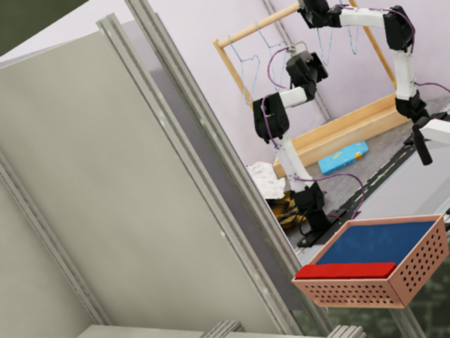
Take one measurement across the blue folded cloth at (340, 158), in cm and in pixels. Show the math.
True size ≈ 19.0 cm
Edge pixels: (320, 169), (366, 146)
Size in pixels = √((366 - 320)² + (169 - 146)²) = 51 px
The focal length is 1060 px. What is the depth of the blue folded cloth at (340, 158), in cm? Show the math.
Depth = focal length · true size / size in pixels = 1060 · 19.0 / 51 = 394.9 cm
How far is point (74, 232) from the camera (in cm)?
355.2
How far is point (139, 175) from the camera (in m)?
3.043
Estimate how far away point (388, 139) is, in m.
3.858
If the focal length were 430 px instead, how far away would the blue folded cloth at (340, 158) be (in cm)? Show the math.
Depth = focal length · true size / size in pixels = 430 · 19.0 / 51 = 160.2 cm
